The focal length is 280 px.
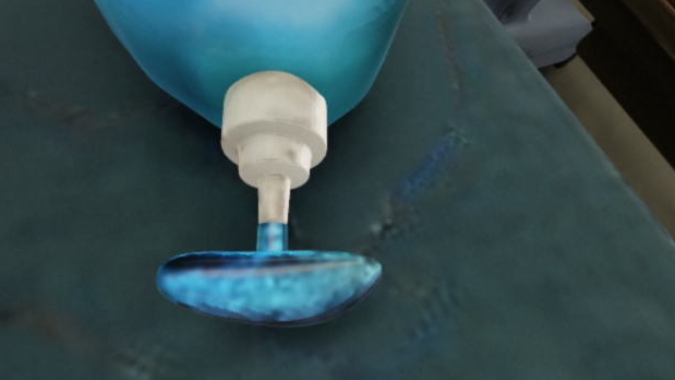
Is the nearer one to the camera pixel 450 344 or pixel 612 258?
pixel 450 344

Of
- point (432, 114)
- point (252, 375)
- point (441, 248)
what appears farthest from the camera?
point (432, 114)

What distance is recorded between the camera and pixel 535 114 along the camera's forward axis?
7.01 inches

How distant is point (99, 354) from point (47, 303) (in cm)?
2.7

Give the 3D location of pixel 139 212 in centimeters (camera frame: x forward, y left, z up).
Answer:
(10.7, 8.2, -0.9)

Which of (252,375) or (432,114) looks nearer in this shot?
(252,375)

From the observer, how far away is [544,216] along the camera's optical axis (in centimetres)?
14.9

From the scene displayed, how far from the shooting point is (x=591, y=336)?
12.7cm

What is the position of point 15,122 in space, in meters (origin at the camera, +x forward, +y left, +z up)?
(0.110, 0.139, 0.029)

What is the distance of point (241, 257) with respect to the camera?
6.4cm

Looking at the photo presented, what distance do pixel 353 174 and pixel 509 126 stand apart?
0.101 meters

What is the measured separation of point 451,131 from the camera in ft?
0.521

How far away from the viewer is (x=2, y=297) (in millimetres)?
85

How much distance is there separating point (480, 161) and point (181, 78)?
0.144m

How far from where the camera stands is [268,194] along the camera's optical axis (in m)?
0.077

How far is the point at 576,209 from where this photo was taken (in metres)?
0.155

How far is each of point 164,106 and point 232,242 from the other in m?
0.076

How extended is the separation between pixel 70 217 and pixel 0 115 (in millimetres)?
60

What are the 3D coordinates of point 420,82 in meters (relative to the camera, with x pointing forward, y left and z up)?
(0.169, -0.047, 0.062)

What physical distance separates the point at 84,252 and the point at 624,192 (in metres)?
0.266

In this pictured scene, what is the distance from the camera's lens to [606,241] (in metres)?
0.150

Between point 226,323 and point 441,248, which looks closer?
point 226,323

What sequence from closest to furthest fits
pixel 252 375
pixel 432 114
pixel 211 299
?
1. pixel 211 299
2. pixel 252 375
3. pixel 432 114
